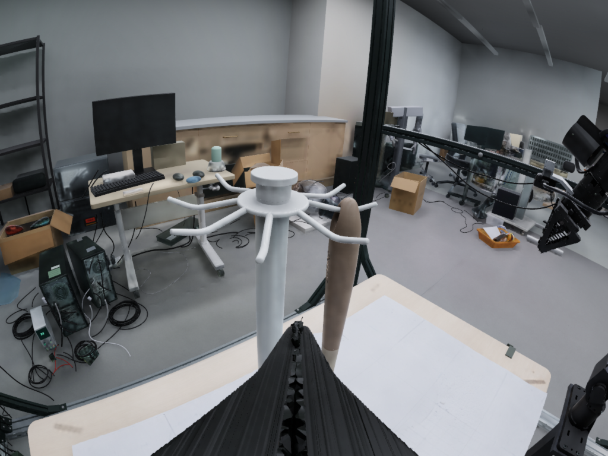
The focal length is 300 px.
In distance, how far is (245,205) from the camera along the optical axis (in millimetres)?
148

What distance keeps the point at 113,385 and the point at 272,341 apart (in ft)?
4.28

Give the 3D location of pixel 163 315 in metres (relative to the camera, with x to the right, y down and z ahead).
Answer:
(-0.770, 0.480, 1.456)

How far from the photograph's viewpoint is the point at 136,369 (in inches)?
43.56

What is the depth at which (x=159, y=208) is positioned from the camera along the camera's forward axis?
5.874 ft

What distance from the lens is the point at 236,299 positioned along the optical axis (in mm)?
1653

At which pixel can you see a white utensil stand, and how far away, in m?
(265, 203), 0.151 m

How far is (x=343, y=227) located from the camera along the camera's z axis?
162mm

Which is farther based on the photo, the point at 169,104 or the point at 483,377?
the point at 169,104

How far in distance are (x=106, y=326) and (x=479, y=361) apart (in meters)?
1.66

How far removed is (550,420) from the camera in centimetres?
82.7

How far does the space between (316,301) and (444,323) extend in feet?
3.21

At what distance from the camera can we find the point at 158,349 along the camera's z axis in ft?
4.07

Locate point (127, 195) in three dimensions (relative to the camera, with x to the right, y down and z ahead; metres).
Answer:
(-0.908, -0.169, 1.335)

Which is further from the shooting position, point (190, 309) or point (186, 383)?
point (190, 309)

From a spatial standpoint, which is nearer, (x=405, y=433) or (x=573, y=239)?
(x=573, y=239)

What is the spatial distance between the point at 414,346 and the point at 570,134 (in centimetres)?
52.6

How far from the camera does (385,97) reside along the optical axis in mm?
1303
